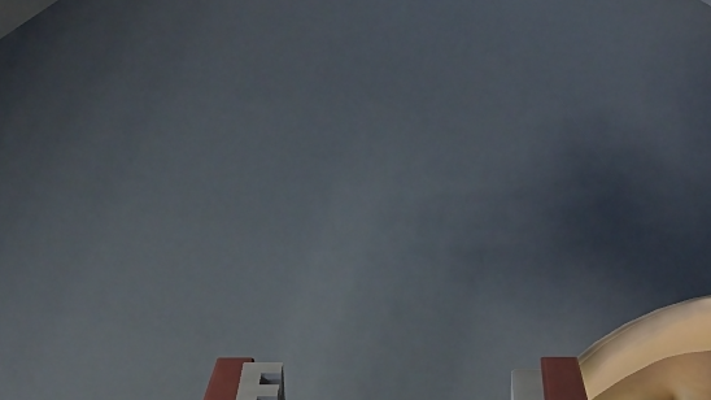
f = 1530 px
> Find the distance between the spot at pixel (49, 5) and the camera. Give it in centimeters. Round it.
It's roughly 38 centimeters from the lens.
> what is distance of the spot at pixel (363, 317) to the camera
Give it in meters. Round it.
The depth is 0.33 meters.
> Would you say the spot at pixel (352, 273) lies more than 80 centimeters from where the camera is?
no
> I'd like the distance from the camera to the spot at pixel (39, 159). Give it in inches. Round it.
The spot at pixel (39, 159) sits about 14 inches away.
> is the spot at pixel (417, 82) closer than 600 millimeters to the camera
yes
